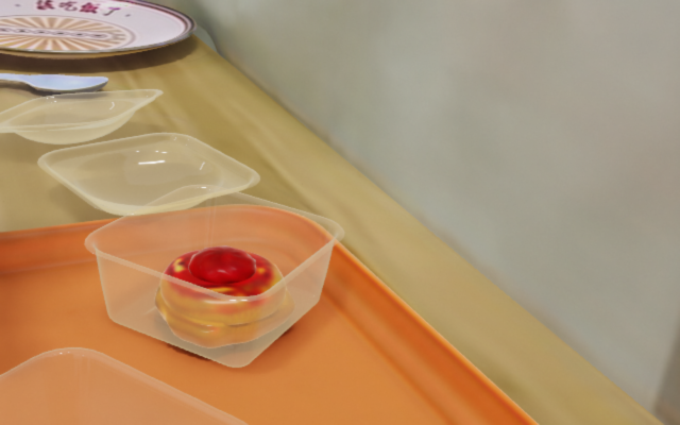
From the camera, how far is the point at column 293, row 375?
[A] 0.266 meters
[B] 0.123 meters
=> [A] 0.266 meters
From the camera, how far is the clear plastic dessert box located at column 257, row 230?
[A] 0.602 meters
[B] 0.315 meters
=> [B] 0.315 meters
From the camera, how far is the light blue plastic spoon located at column 83, row 84?
[A] 0.518 meters
[B] 0.771 meters
[C] 1.149 meters
=> [A] 0.518 meters
From the camera, how far is the clear container lid located at column 83, row 124?
[A] 0.756 meters
[B] 0.390 meters
=> [B] 0.390 meters
From the camera, how far is the point at column 4, row 16?
[A] 0.176 meters
[B] 0.273 meters
[C] 0.658 meters
[D] 0.424 meters
=> [C] 0.658 meters
From the camera, how far is the point at column 242, row 285?
[A] 0.033 meters
[B] 0.067 meters
[C] 0.136 meters
[D] 0.274 meters
=> [D] 0.274 meters
For this photo, is the point at column 291, row 412 or the point at column 216, row 55 closer to the camera?
[A] the point at column 216, row 55
[B] the point at column 291, row 412
=> [B] the point at column 291, row 412
